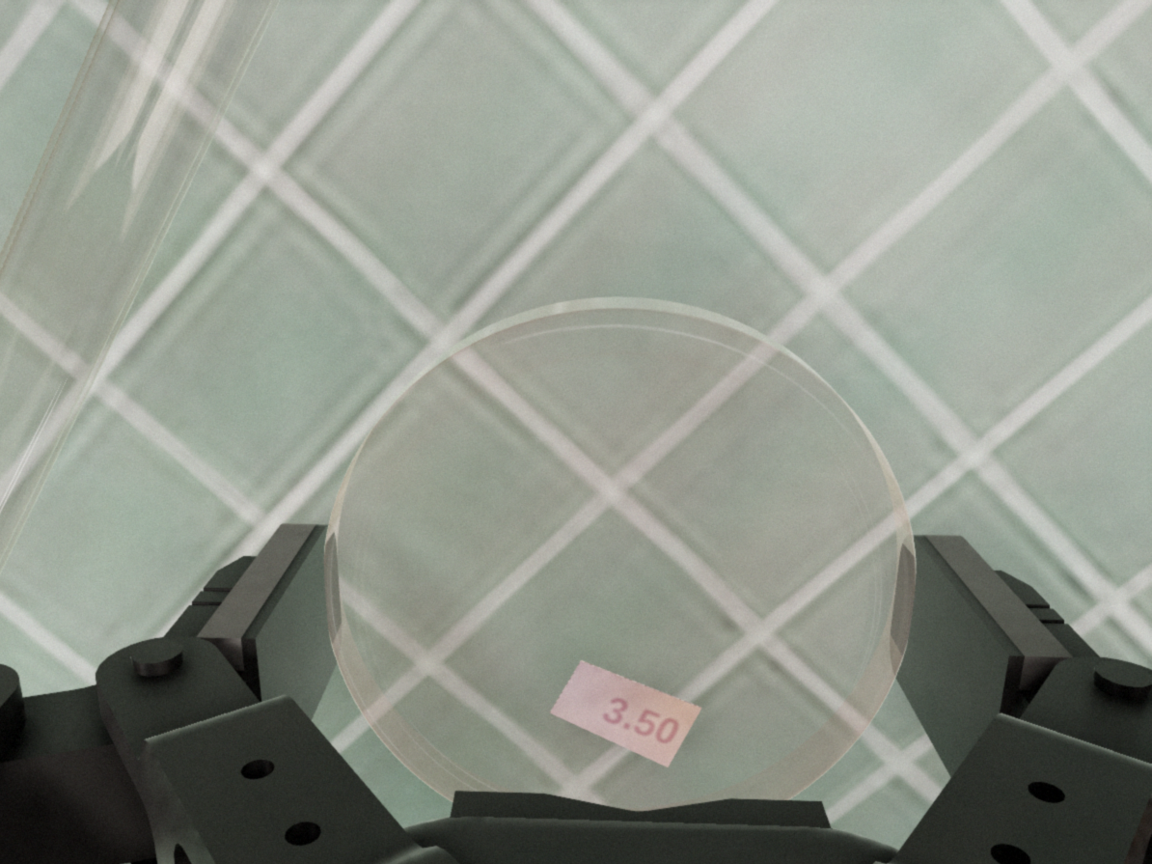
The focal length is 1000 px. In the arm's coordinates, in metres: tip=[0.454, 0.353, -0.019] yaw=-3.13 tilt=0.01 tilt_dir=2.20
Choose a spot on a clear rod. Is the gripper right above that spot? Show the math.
Clear rod: at (64, 234)
Going straight down, the gripper lands at: (607, 512)
Offset right in the picture: about -0.079 m
Offset up in the picture: about 0.050 m
Picture right, in the arm's axes = (cos(yaw), sin(yaw)) = (cos(-3.13), sin(-3.13)) = (-1.000, -0.012)
Picture up, in the arm's axes = (-sin(yaw), cos(yaw)) = (0.012, -1.000)
Move = offset right * picture right + offset up * picture up = -0.079 * (-1.000, -0.012) + 0.050 * (0.012, -1.000) = (0.080, -0.049) m
Goal = tip + move = (0.454, 0.353) + (0.080, -0.049) = (0.534, 0.304) m
Distance to move = sqrt(0.080^2 + (-0.049)^2) = 0.094 m
Lined up (within 0.02 m)? 0.094 >= 0.02, so no
